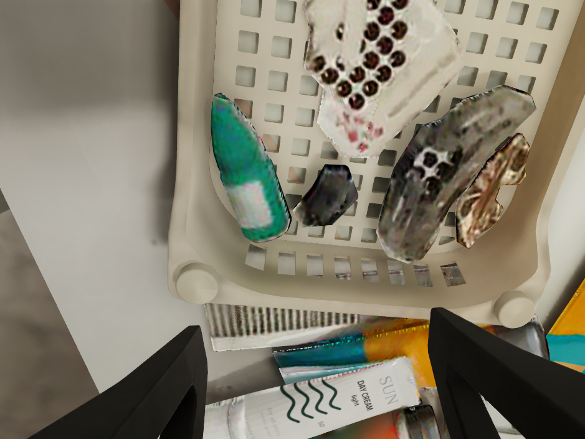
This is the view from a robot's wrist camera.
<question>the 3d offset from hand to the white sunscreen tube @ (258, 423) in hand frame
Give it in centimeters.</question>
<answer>left by 2.7 cm, down by 13.6 cm, forward by 9.3 cm</answer>
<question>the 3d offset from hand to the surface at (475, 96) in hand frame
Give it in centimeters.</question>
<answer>right by 7.7 cm, up by 3.5 cm, forward by 11.4 cm</answer>
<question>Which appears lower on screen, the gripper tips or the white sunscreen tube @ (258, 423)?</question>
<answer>the white sunscreen tube @ (258, 423)</answer>
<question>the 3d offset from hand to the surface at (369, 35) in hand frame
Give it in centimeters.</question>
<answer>right by 3.0 cm, up by 5.9 cm, forward by 12.3 cm</answer>
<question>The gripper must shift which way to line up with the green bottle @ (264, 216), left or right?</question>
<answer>left</answer>
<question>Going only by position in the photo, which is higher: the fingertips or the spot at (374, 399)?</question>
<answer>the fingertips</answer>
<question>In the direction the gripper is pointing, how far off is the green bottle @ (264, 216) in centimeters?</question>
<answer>10.0 cm</answer>
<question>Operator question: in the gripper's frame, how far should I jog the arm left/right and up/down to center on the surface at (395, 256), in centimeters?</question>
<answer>right by 4.5 cm, down by 3.9 cm</answer>
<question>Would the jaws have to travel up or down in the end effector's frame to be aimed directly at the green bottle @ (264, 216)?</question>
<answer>down</answer>
